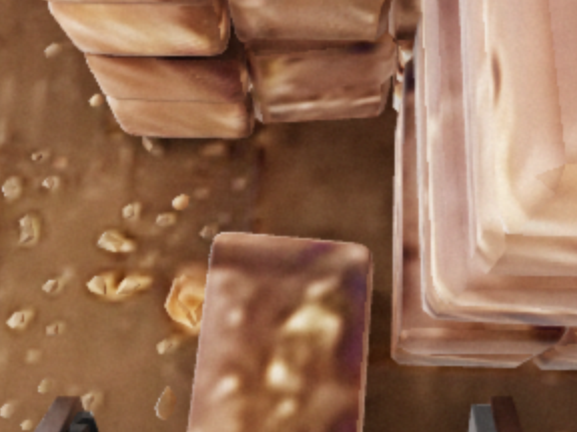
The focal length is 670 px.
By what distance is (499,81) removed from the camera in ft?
0.207

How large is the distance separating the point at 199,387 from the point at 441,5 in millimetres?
71

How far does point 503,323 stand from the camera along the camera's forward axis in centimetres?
10.9

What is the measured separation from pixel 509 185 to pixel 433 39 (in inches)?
1.73

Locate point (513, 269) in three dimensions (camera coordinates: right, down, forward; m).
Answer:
(0.027, 0.006, 0.078)

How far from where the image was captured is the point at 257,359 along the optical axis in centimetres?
11.2

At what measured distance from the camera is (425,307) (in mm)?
109

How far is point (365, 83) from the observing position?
141mm

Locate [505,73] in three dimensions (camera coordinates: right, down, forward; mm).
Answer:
(20, -13, 61)

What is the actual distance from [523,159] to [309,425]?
2.67 inches

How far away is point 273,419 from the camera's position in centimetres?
10.9

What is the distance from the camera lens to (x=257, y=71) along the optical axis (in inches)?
5.39

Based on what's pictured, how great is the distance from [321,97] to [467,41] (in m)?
0.067

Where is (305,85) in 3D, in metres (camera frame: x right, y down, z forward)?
(0.004, -0.027, 0.143)

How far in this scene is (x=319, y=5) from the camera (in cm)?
11.9

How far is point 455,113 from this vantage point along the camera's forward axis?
0.089m
